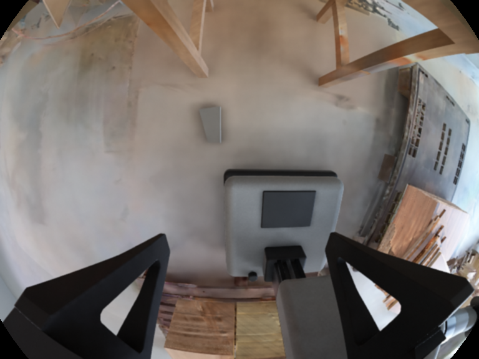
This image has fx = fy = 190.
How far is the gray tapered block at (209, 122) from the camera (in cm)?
77.1
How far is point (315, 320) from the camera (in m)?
0.29
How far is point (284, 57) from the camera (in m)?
0.69
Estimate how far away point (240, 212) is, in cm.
68.5
